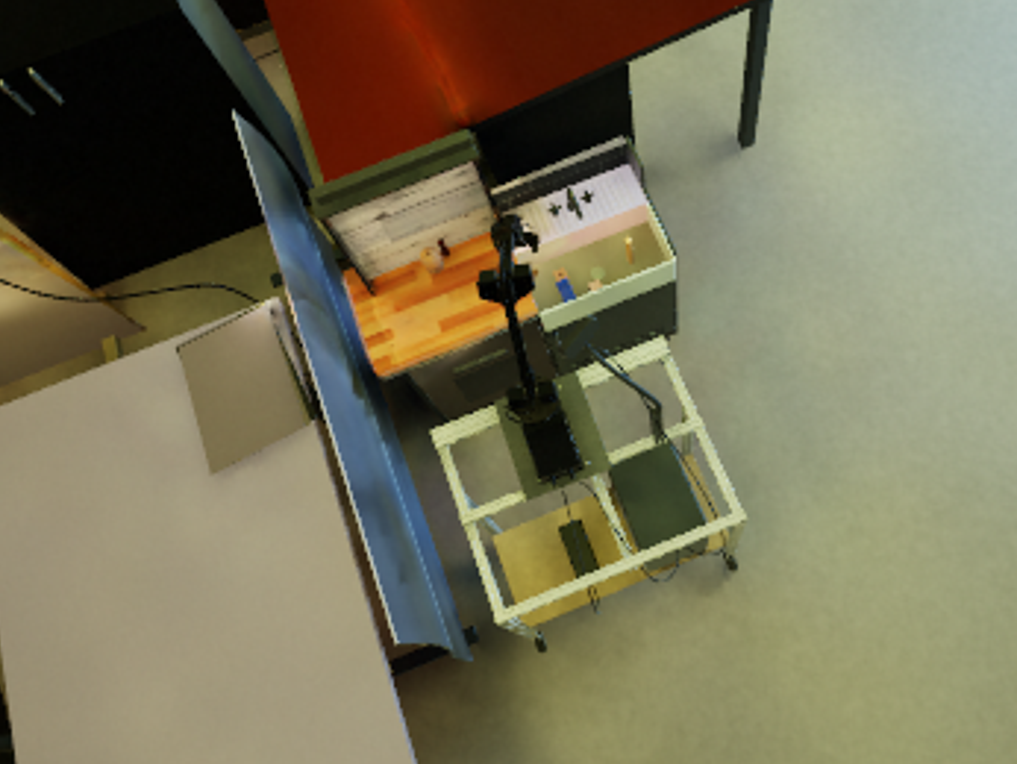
The distance between the camera and the flat rectangular panel seen at (227, 365) comes out to 2.07 meters.
To fit around the flat rectangular panel seen at (227, 365), the fingers should spread 0.22 meters.
